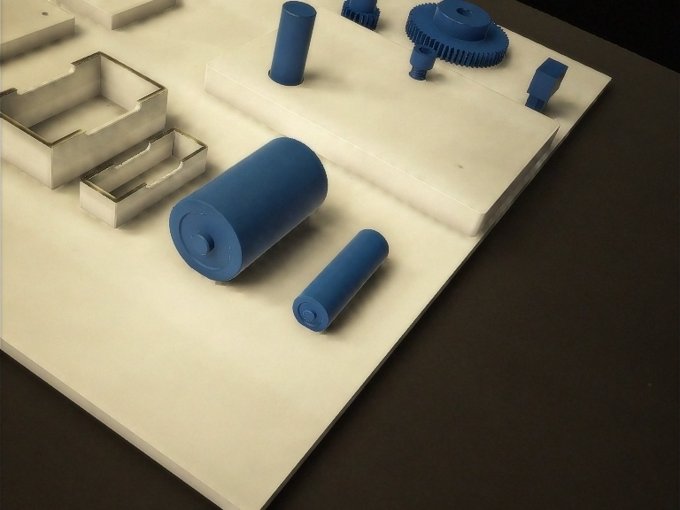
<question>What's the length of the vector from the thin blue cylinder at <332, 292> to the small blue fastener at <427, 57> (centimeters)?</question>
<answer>~17.1 cm.</answer>
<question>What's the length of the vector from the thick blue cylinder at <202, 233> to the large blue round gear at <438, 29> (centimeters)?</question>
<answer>~25.5 cm.</answer>
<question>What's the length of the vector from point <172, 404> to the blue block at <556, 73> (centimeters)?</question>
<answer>~28.5 cm.</answer>
